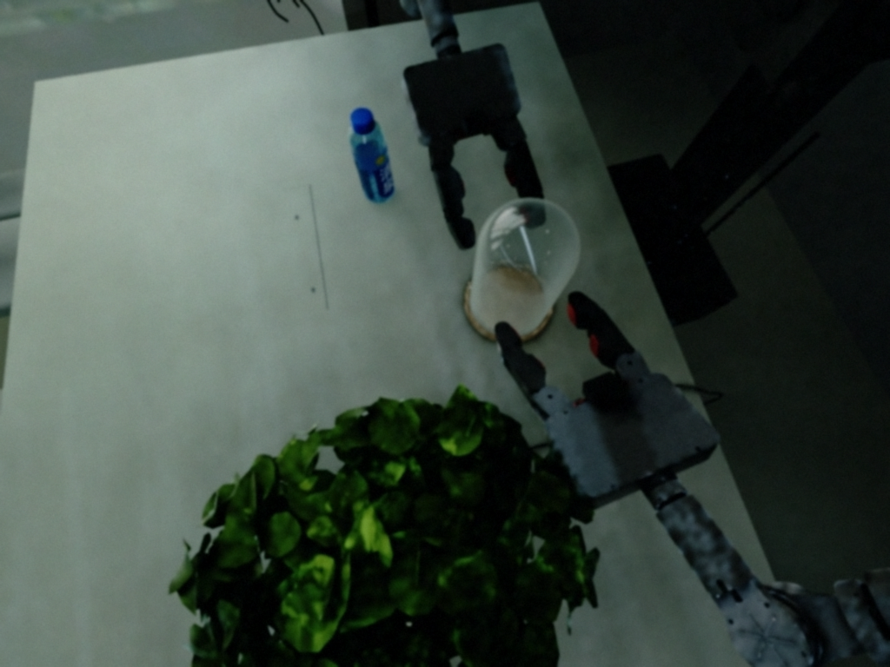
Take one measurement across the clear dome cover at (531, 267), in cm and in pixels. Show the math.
True size ≈ 14.3 cm
Endpoints: (474, 260), (572, 273)
Size in the image = sqrt((572 - 474)^2 + (273 - 260)^2) = 99 px
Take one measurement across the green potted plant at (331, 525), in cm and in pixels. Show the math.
True size ≈ 45.6 cm
Endpoints: (198, 525), (576, 525)
Size in the image = 576 - 198 = 378 px
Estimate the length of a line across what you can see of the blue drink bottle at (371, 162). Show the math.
True size ≈ 6.5 cm
Endpoints: (355, 166), (389, 159)
Size in the image = sqrt((389 - 355)^2 + (166 - 159)^2) = 35 px
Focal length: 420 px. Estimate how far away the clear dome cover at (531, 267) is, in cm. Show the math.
Distance = focal length * true size / size in the image = 420 * 14.3 / 99 = 60.7 cm
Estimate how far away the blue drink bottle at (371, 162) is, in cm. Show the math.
Distance = focal length * true size / size in the image = 420 * 6.5 / 35 = 78.0 cm
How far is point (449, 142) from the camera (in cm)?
68.7
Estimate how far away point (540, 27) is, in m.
1.058
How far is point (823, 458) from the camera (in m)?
1.445
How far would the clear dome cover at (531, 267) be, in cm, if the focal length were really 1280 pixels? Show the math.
Distance = focal length * true size / size in the image = 1280 * 14.3 / 99 = 184.9 cm
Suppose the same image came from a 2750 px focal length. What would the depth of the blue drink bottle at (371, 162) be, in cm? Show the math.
Distance = focal length * true size / size in the image = 2750 * 6.5 / 35 = 510.7 cm
